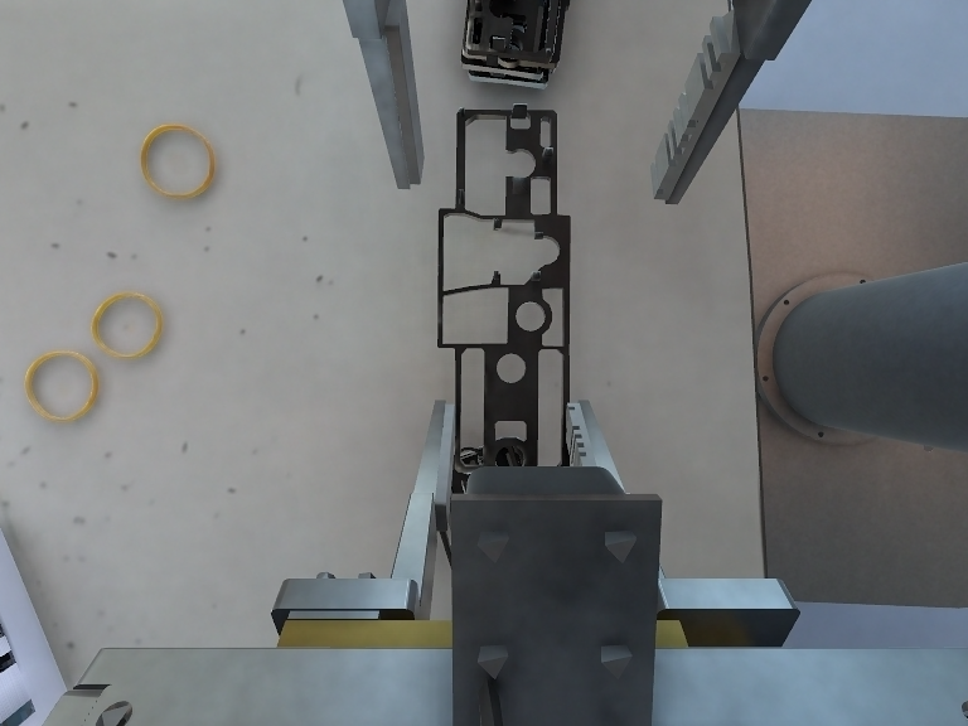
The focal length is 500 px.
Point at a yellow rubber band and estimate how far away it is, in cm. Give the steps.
Position in the image: (213, 160)
Endpoints: (141, 161), (215, 161)
Apparent size = 215 − 141 = 74 px
True size ≈ 3.2 cm
Distance from the camera = focal length × true size / apparent size = 500 × 3.2 / 74 = 21.6 cm
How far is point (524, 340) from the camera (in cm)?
16.7
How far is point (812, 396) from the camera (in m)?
0.51
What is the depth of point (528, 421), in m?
0.17
